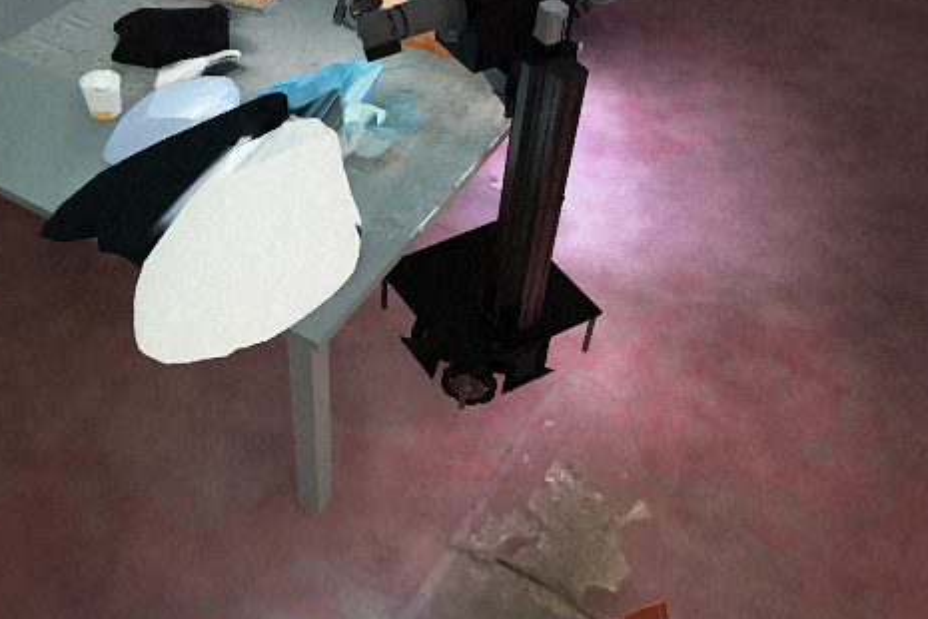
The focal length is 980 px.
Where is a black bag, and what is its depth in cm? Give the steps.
Location: (174, 34)
Edge pixels: (118, 40), (229, 34)
Size in pixels = sqrt((229 - 118)^2 + (40 - 34)^2) = 111 px
True size: about 33.4 cm
Distance from the camera = focal length * true size / size in pixels = 980 * 33.4 / 111 = 294.9 cm
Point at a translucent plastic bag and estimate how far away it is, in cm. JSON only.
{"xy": [378, 144], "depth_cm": 256.7}
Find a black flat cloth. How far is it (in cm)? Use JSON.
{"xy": [128, 212], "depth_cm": 225.8}
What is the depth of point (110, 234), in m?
2.246
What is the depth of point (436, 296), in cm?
298.4
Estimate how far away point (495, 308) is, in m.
2.866
